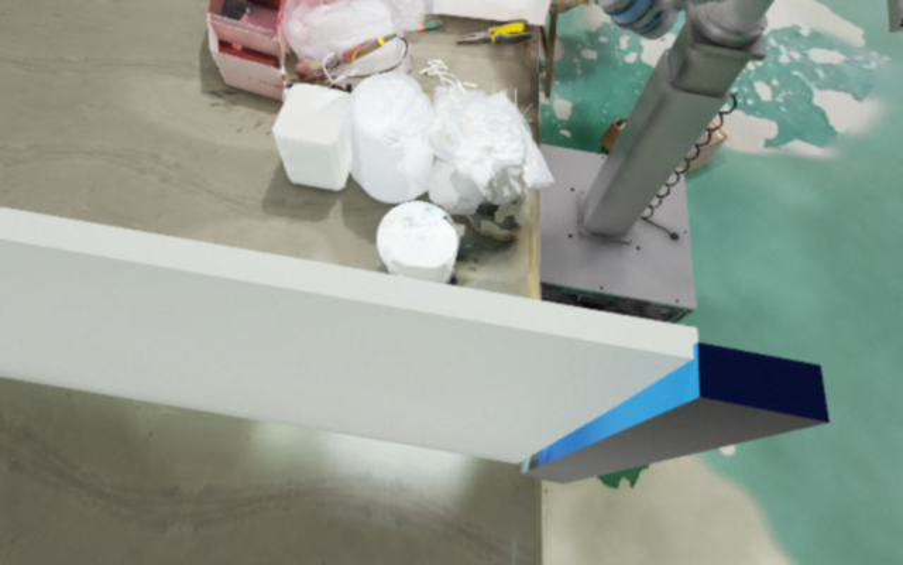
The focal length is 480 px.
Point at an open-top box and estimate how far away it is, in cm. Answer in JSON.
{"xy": [233, 60], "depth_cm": 97.4}
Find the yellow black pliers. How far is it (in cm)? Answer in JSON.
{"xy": [500, 31], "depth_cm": 119.4}
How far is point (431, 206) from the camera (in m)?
0.841
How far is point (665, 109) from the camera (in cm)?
107.0
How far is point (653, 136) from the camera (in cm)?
114.1
